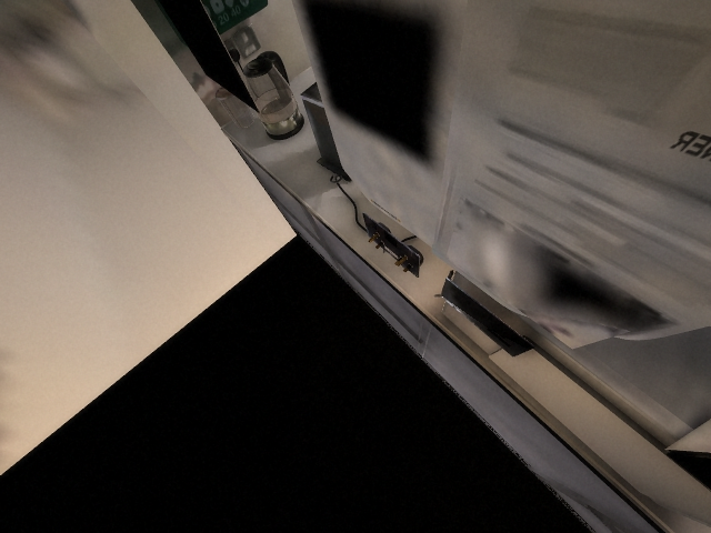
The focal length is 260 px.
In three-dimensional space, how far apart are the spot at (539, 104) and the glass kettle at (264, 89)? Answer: 1023 mm
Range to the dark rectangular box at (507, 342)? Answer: 397 mm
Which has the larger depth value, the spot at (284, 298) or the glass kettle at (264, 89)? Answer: the spot at (284, 298)
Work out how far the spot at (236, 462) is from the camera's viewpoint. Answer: 1365 mm
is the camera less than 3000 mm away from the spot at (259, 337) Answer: yes
